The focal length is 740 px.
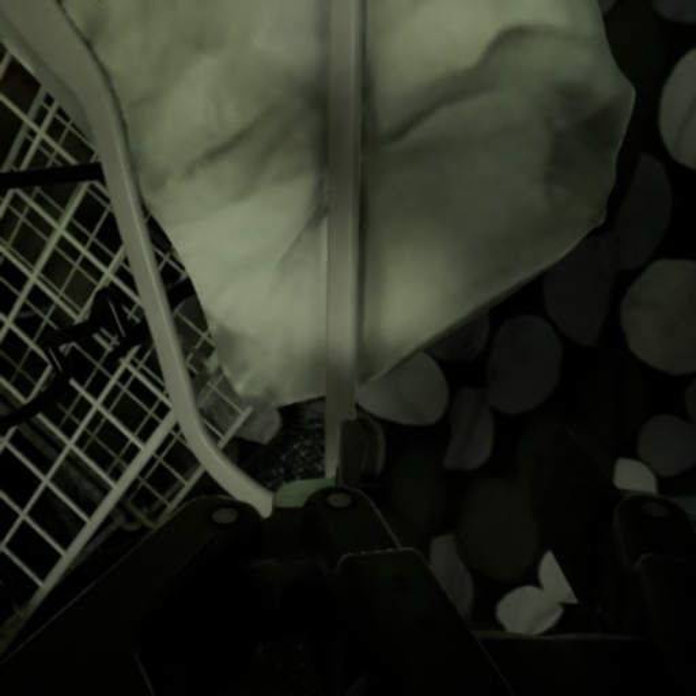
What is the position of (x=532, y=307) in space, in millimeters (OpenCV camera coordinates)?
(146, -32, 583)

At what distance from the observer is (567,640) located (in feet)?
0.31

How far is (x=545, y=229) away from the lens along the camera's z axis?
0.26 meters

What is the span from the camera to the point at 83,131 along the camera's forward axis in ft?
0.87

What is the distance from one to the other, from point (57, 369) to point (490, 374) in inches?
14.89

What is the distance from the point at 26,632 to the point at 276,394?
61.4 cm

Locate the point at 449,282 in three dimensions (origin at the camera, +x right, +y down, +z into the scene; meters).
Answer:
(0.037, -0.024, 0.269)

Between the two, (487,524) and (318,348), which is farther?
(487,524)

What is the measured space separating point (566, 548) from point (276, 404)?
0.15 m

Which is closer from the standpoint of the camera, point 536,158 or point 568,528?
point 568,528

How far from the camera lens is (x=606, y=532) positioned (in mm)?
129

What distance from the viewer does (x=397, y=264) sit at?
0.863 ft

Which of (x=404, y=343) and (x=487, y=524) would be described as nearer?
(x=404, y=343)

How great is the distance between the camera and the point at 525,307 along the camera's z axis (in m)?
0.58

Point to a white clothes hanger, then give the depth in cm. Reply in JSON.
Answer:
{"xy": [57, 31], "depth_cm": 25.3}

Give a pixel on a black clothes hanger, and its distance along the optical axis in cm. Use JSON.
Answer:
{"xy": [110, 298], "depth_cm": 29.8}

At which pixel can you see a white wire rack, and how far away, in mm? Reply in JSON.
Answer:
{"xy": [180, 496], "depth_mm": 568}

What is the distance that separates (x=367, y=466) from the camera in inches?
5.39

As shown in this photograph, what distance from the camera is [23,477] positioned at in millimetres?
780

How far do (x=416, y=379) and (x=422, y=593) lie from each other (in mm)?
544
